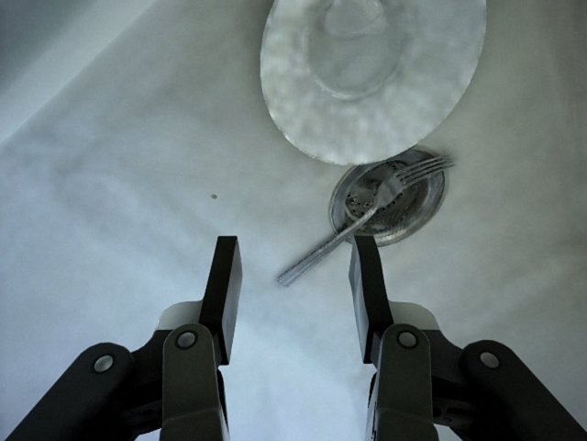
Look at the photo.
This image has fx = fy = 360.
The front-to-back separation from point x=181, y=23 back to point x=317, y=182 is 113 mm.
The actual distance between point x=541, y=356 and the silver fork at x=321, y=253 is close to 296 mm.
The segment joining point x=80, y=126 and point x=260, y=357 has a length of 249 mm.
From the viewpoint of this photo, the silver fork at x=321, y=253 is 363 mm away.
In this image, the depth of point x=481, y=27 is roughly 213 mm.
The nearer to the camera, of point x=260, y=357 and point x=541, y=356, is point x=260, y=357.
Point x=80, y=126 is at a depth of 231 mm.
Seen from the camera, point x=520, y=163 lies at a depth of 344 mm.
